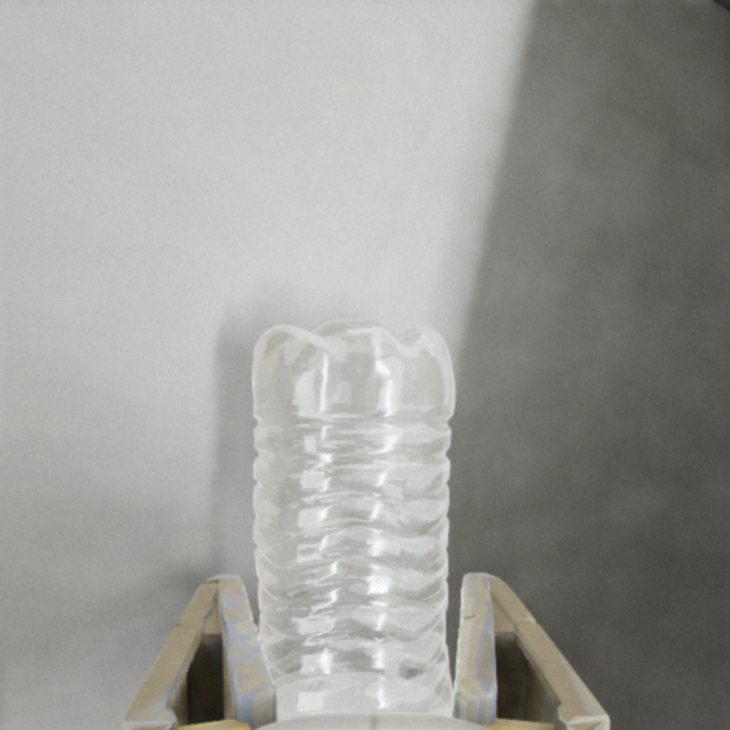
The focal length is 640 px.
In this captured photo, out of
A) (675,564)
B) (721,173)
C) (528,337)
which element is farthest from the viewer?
(721,173)

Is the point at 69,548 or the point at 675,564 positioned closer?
the point at 69,548

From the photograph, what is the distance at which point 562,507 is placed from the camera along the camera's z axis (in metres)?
0.271

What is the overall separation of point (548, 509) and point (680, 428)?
0.082 m

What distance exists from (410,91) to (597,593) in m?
0.223

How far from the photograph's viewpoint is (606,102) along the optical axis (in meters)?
0.292

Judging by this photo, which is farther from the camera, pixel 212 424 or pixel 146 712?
pixel 212 424

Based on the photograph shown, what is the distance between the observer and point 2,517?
0.194 meters

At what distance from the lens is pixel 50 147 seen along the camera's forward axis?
204mm

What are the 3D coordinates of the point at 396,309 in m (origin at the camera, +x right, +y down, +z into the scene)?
(0.012, -0.021, 0.247)

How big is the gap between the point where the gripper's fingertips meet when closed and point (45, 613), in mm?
94

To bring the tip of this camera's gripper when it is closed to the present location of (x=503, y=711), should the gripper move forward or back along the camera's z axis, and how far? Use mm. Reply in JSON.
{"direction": "back", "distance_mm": 49}

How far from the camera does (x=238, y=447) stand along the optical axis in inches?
8.72

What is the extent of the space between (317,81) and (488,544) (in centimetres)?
19.1

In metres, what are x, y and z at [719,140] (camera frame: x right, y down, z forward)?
(0.175, -0.111, 0.317)

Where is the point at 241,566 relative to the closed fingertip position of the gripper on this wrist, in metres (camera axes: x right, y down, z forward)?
(-0.039, -0.005, 0.017)

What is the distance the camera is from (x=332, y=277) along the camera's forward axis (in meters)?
0.238

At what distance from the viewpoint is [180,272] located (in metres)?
0.217

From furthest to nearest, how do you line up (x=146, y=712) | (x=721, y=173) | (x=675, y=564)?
(x=721, y=173)
(x=675, y=564)
(x=146, y=712)

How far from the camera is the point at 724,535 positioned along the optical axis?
305mm

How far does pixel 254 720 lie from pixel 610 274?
0.782 ft

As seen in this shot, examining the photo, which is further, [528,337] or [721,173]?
[721,173]

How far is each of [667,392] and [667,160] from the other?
11.0cm

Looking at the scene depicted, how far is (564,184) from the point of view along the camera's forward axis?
0.280m

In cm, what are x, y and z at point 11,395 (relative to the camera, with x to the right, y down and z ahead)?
(-10.8, 0.9, 19.7)

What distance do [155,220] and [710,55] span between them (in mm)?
283

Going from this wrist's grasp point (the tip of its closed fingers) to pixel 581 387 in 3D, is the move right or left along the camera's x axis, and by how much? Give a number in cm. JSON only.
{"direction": "right", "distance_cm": 9.7}
